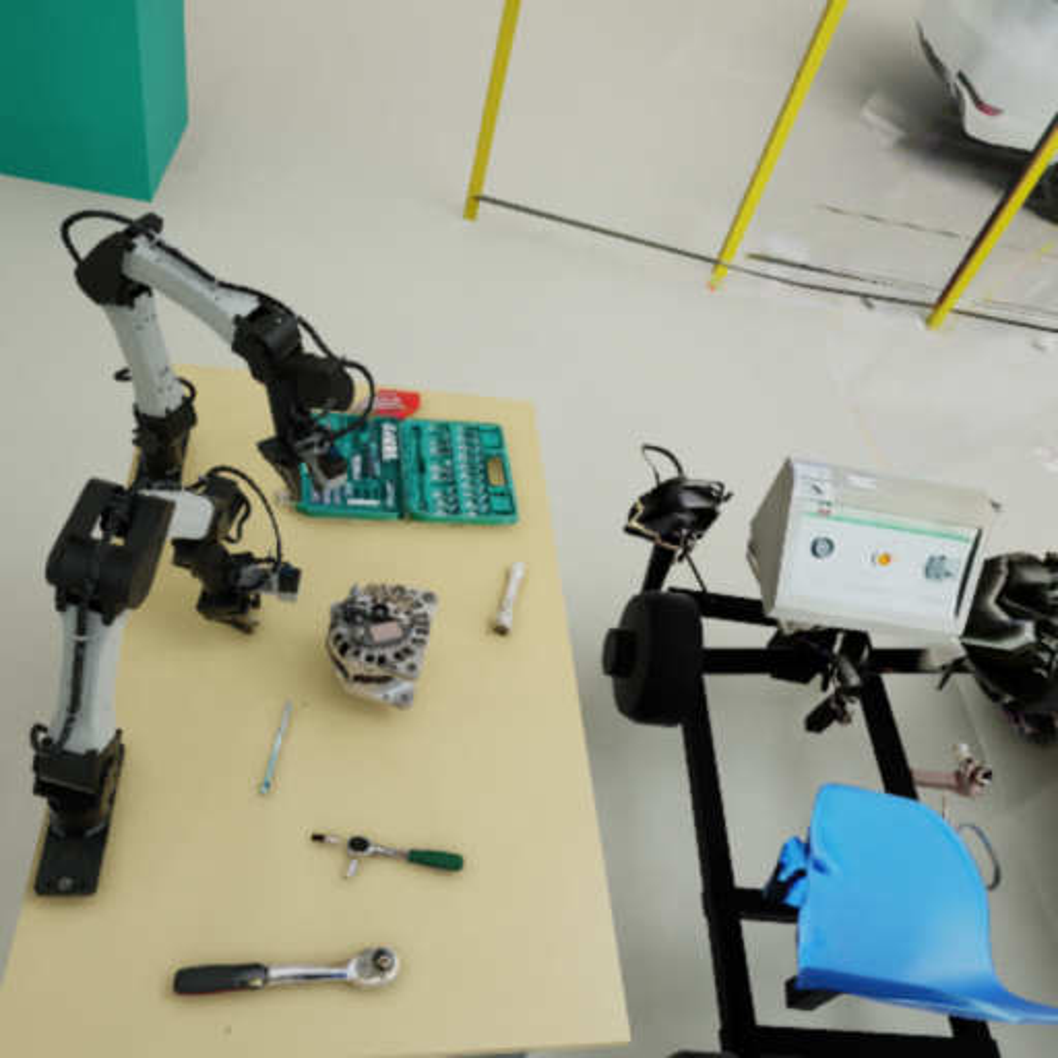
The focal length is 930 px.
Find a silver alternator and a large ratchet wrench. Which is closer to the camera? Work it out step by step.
Silver alternator: at (393, 635), depth ~ 130.3 cm
Large ratchet wrench: at (381, 974), depth ~ 112.9 cm
Compare the depths: 112.9 < 130.3
Closer: large ratchet wrench
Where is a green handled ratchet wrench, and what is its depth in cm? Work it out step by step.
Pixel: (455, 864)
Edges: (347, 845), (464, 863)
Apparent span = sqrt((464 - 347)**2 + (863 - 845)**2) = 118 px
Actual span ~ 15.8 cm
Distance from the camera = focal length * actual span / apparent span = 930 * 15.8 / 118 = 124.5 cm
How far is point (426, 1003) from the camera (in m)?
1.144
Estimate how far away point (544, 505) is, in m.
1.755
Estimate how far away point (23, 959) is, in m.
1.077
